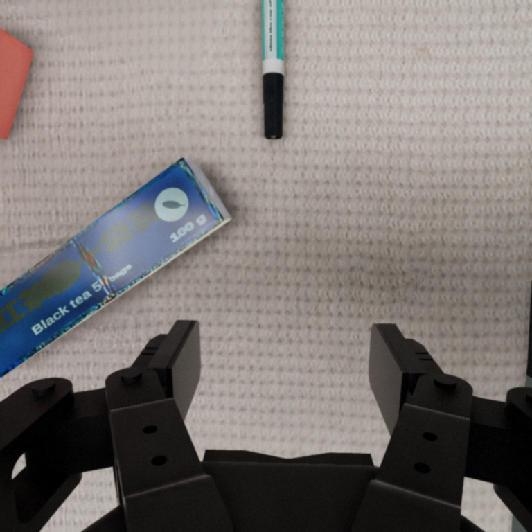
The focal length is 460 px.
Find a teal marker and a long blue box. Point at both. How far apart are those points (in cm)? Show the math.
Teal marker: at (277, 21), depth ≈ 32.3 cm
Long blue box: at (73, 277), depth ≈ 31.2 cm
Offset across the image ≈ 22.9 cm
Depth offset = 32.3 - 31.2 = 1.1 cm
Total distance = √(offset across the image² + depth offset²) = √(22.9² + 1.1²) = 22.9 cm
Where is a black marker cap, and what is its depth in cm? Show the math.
Location: (276, 111)
Opposite edges: (263, 105), (283, 105)
Span in the image = 283 - 263 = 20 px
True span ≈ 1.5 cm
Depth = focal length × true span / span in the image = 460 × 1.5 / 20 = 34.5 cm
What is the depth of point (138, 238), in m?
0.308
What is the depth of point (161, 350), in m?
0.126
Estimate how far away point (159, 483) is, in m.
0.068
